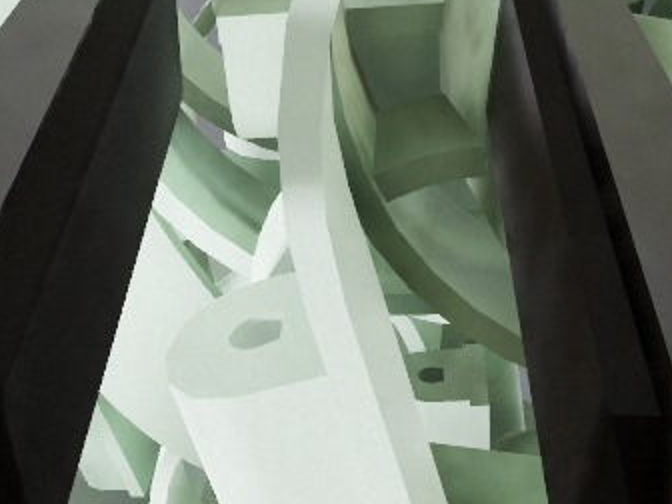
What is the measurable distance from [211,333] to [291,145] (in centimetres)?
2.8

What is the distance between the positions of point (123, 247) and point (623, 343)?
31 mm

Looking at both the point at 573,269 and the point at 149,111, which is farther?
the point at 149,111

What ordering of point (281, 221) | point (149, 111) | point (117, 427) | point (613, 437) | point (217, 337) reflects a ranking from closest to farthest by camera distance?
point (613, 437) → point (149, 111) → point (217, 337) → point (281, 221) → point (117, 427)

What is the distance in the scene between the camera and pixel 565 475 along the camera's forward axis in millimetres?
49

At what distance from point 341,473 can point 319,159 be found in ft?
0.09

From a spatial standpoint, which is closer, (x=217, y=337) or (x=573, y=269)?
(x=573, y=269)

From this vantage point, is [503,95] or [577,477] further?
[503,95]

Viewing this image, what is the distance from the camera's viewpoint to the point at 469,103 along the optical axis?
0.346ft

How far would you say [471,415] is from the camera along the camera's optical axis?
0.17 m

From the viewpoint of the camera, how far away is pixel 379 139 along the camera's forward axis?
111 millimetres

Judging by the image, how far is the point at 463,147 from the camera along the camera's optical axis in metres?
0.10

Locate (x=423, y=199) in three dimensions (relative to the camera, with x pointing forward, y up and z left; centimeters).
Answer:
(11.7, 0.6, -1.0)

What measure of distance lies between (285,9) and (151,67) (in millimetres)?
51

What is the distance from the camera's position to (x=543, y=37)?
0.07 meters

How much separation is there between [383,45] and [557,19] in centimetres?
5.1

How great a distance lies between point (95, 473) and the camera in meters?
0.22

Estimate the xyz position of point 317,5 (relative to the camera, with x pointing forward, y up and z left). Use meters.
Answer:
(0.069, 0.016, 0.001)

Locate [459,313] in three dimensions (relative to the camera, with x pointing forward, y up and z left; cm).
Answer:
(10.6, -0.6, -1.2)

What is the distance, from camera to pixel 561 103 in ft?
0.20

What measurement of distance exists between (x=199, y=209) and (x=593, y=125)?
7.6 cm

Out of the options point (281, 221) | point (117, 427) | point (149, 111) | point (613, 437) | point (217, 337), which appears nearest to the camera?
point (613, 437)

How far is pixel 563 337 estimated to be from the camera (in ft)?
0.17
